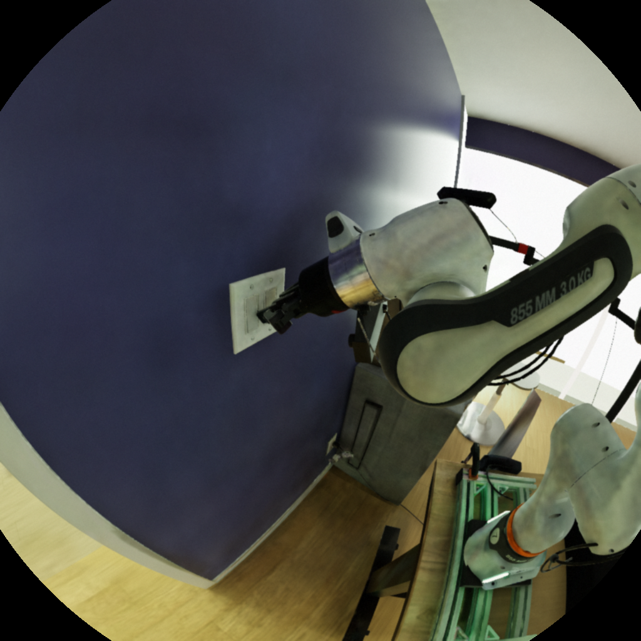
Prompt: The light switch at (259, 287) is how far from the surface at (153, 116) in cm?
Response: 30.7

Prompt: What's the camera's distance to the surface at (316, 573) in cm?
Response: 81.5

Prompt: So which is further, the light switch at (259, 287) or the surface at (153, 116)?
Response: light switch at (259, 287)

Prompt: From this vantage point, how far off is the surface at (194, 290) in cm?
Response: 33.0

